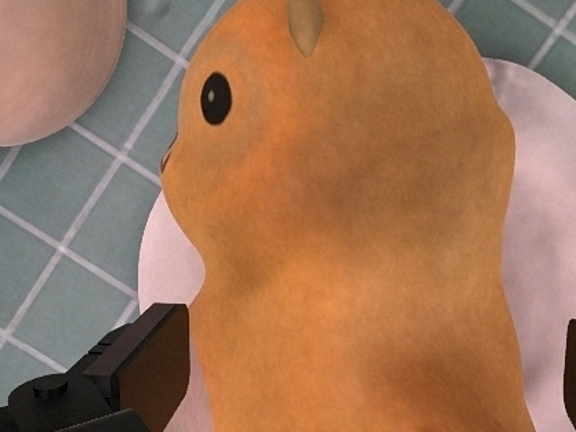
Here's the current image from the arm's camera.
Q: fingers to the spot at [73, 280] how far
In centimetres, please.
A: 17.3 centimetres
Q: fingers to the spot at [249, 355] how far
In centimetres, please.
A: 3.6 centimetres
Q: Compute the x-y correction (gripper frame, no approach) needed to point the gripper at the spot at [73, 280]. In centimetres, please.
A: 13.1 centimetres left, then 2.6 centimetres down
